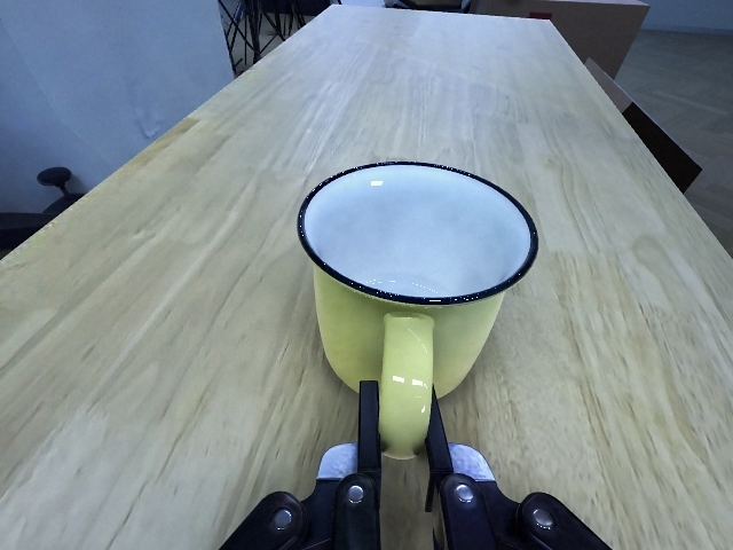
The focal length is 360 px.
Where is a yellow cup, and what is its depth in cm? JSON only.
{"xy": [378, 266], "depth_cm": 21.6}
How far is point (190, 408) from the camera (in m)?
0.176
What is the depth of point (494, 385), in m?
0.190
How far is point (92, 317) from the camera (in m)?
0.211
